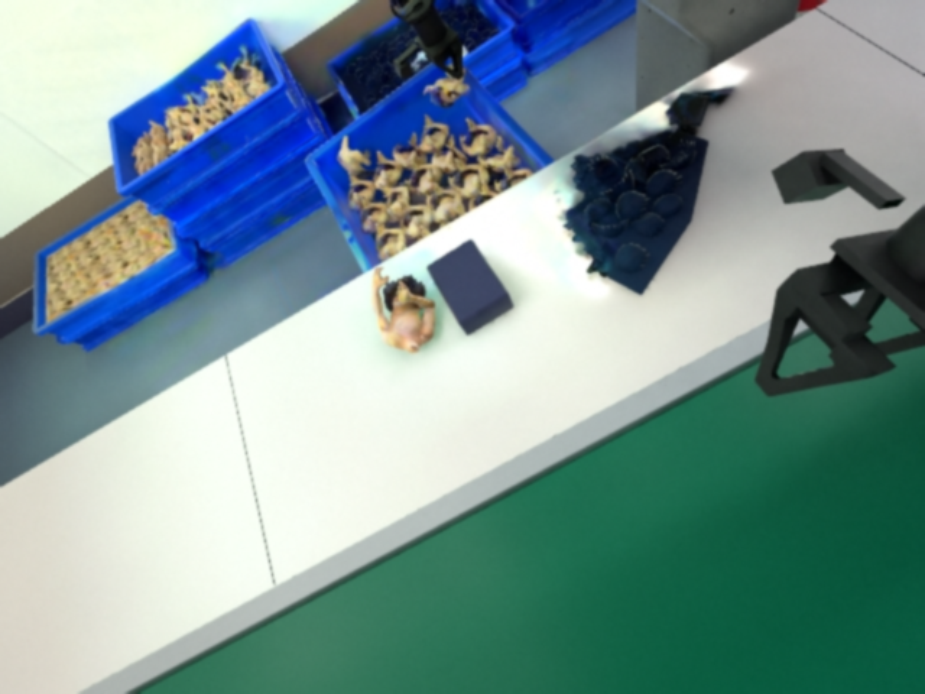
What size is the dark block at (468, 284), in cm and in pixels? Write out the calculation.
True size: about 11.3 cm
Edge pixels: (448, 252), (491, 320)
Size in the image = sqrt((491 - 448)^2 + (320 - 252)^2) = 80 px
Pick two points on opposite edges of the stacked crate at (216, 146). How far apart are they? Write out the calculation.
True size: about 66.5 cm
Edge pixels: (115, 174), (280, 65)
Size in the image = sqrt((280 - 115)^2 + (174 - 65)^2) = 198 px
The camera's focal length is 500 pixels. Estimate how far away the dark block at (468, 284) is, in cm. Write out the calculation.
Depth = focal length * true size / size in the image = 500 * 11.3 / 80 = 70.6 cm
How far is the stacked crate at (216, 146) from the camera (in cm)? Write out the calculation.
Depth = focal length * true size / size in the image = 500 * 66.5 / 198 = 167.9 cm
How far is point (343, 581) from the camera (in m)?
0.59
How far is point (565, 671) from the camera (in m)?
0.49
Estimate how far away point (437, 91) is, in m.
1.12
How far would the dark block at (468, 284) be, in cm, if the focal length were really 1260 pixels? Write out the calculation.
Depth = focal length * true size / size in the image = 1260 * 11.3 / 80 = 178.0 cm
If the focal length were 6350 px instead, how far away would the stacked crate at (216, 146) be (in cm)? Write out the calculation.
Depth = focal length * true size / size in the image = 6350 * 66.5 / 198 = 2132.7 cm
